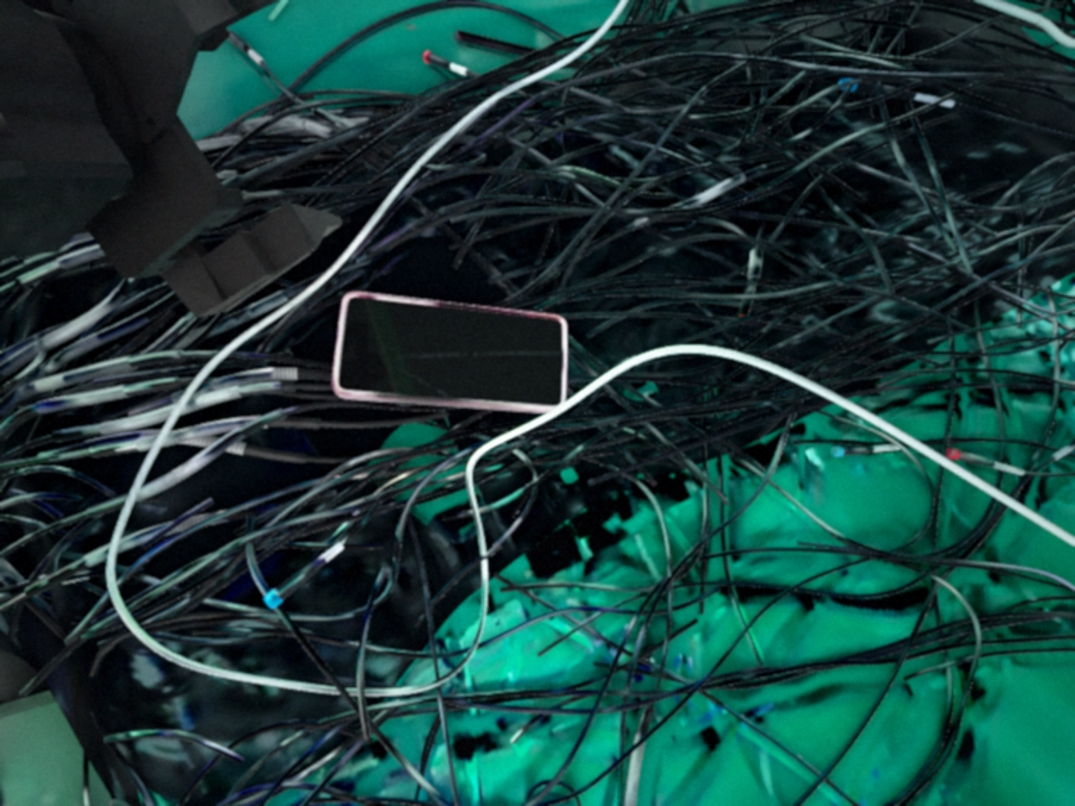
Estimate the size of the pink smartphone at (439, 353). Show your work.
Real size ≈ 16.3 cm
Opposite edges: (337, 343), (566, 366)
Size in pixels = √((566 − 337)² + (366 − 343)²) = 230 px
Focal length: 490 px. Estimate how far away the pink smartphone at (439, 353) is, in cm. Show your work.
Depth = focal length × real size / size in pixels = 490 × 16.3 / 230 = 34.7 cm
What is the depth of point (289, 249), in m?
0.210
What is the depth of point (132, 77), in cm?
16.2
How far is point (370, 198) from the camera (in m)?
0.375
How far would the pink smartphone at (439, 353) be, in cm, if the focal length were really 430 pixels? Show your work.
Depth = focal length × real size / size in pixels = 430 × 16.3 / 230 = 30.5 cm
